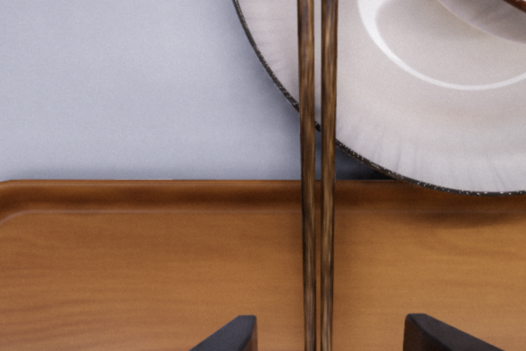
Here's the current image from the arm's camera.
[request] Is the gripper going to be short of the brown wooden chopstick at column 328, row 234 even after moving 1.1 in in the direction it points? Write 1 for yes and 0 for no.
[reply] 1
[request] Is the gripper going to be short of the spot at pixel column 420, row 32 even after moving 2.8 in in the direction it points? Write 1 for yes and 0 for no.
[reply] 1
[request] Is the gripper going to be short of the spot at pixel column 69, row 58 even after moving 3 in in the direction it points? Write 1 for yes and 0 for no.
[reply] 1
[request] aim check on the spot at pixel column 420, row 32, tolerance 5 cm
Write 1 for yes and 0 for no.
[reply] 0
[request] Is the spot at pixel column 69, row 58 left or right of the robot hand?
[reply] left
